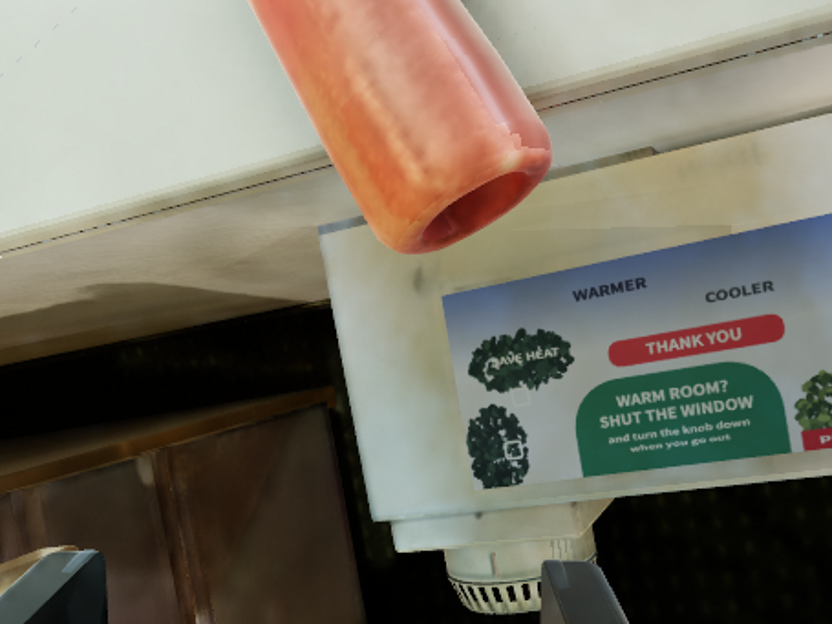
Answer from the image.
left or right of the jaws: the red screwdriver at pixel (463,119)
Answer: right
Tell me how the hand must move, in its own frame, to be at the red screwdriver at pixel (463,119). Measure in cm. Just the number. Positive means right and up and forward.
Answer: [1.9, 6.8, 2.6]
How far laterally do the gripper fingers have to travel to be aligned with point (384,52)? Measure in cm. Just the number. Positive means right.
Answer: 0.7
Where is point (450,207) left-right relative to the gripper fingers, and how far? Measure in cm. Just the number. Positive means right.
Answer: 1.8
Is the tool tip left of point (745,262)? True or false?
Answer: true
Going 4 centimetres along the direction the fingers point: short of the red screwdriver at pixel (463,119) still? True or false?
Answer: false
